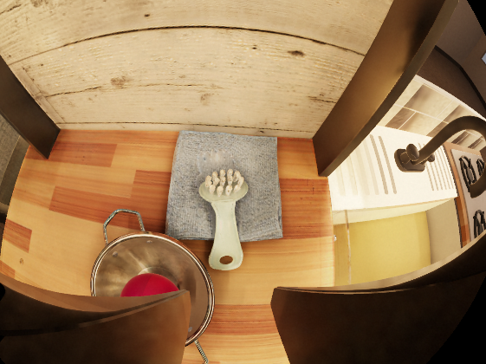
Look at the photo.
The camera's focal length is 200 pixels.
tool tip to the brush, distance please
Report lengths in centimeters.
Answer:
8.3 centimetres
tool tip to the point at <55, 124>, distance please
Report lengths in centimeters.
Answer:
27.4 centimetres
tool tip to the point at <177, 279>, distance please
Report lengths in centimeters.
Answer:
9.6 centimetres
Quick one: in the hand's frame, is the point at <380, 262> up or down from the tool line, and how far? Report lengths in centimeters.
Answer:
13.7 centimetres down
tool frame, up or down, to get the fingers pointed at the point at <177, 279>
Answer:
down
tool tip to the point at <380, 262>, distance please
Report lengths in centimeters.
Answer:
32.7 centimetres
